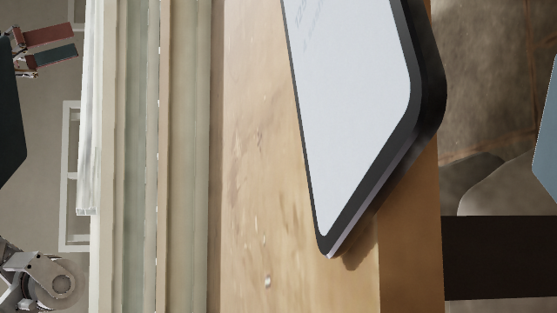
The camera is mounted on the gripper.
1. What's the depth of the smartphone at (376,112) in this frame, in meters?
0.152 m
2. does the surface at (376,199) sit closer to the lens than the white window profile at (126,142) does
yep
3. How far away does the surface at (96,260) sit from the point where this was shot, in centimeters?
159.4 cm
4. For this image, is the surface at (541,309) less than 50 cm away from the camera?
nope
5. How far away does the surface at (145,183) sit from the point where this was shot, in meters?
0.488 m
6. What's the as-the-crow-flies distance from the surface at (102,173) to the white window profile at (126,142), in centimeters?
4.0 cm
